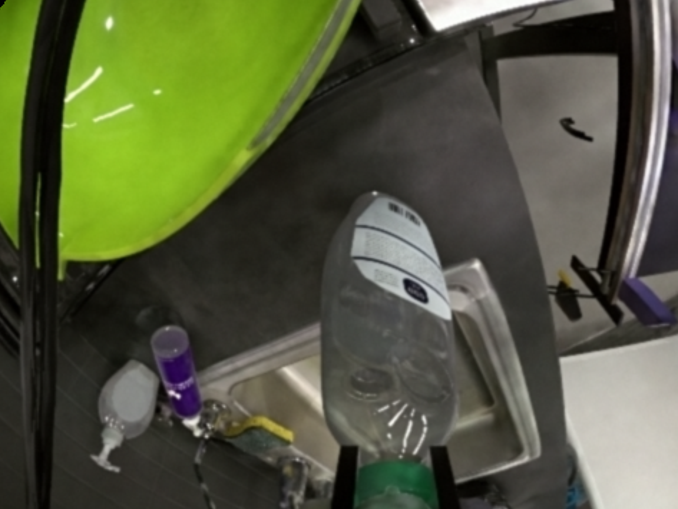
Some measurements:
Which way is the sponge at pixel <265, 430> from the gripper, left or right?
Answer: left
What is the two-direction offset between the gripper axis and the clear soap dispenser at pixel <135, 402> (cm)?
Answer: left 34.9 cm, down 14.3 cm
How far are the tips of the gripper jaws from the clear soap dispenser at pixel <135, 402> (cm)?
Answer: 42.5 cm
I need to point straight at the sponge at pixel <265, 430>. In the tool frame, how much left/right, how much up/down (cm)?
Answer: left 17.8 cm, down 21.8 cm
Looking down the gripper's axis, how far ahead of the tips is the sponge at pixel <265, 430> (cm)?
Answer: 26.2 cm
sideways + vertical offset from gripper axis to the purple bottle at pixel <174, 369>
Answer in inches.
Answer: left 9.9 in, down 3.1 in
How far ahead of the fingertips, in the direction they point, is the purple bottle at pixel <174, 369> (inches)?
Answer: 7.5 in
